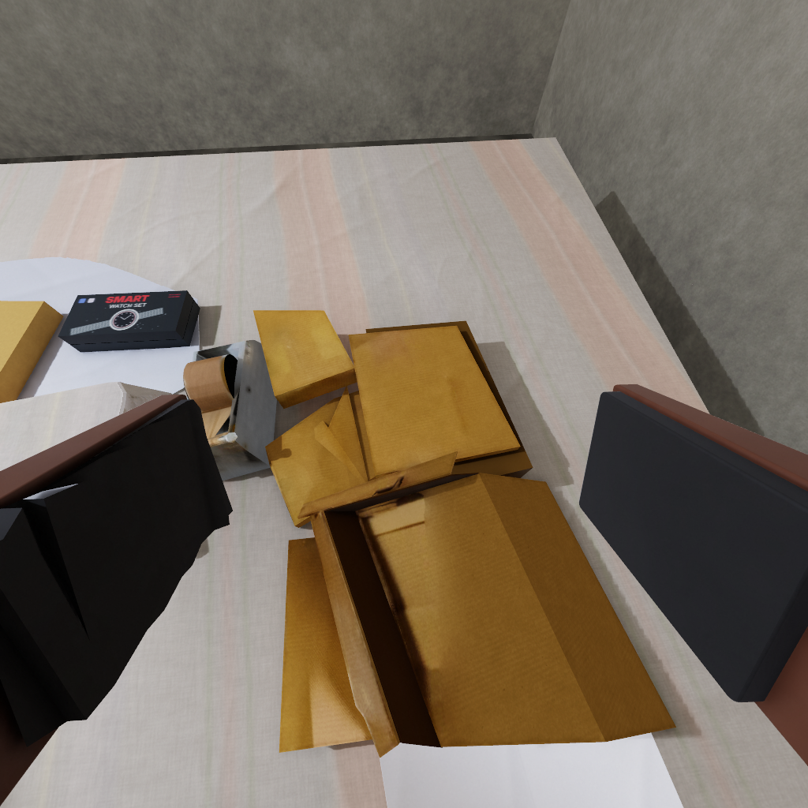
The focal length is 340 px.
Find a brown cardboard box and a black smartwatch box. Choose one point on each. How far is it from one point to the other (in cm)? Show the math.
Brown cardboard box: at (306, 372), depth ≈ 50.8 cm
Black smartwatch box: at (146, 309), depth ≈ 59.5 cm
Gap in the image plane ≈ 32.4 cm
Depth gap = 59.5 − 50.8 = 8.7 cm
Straight-line distance = √(gap in the image plane² + depth gap²) = √(32.4² + 8.7²) = 33.5 cm
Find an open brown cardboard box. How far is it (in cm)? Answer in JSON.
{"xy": [420, 602], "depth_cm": 33.4}
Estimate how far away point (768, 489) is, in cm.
3.4
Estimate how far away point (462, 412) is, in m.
0.475
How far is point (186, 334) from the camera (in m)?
0.607
